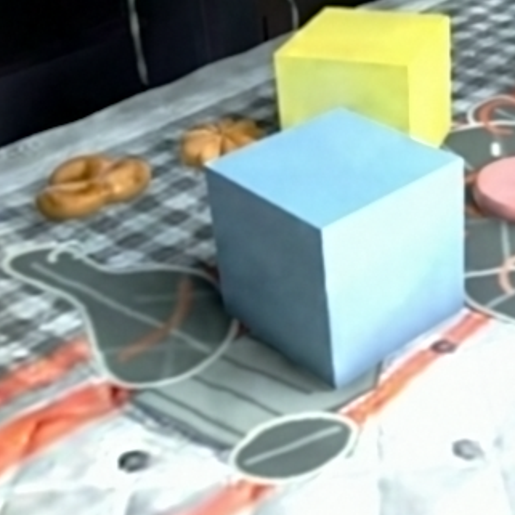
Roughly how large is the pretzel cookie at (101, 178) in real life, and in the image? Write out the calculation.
Physical size ≈ 4.9 cm
Edge pixels: (35, 201), (147, 163)
Size in the image = √((147 − 35)² + (201 − 163)²) = 118 px
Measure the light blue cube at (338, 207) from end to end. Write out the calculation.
Physical size ≈ 9.0 cm
Edge pixels: (325, 114), (363, 371)
Size in the image = √((363 − 325)² + (371 − 114)²) = 260 px
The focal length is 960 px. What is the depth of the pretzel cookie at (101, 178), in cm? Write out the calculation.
Distance = focal length × physical size / size in the image = 960 × 4.9 / 118 = 39.9 cm
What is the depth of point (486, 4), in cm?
62.6
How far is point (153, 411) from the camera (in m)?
0.29
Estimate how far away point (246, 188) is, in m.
0.29
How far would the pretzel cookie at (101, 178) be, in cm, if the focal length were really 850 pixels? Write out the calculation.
Distance = focal length × physical size / size in the image = 850 × 4.9 / 118 = 35.3 cm
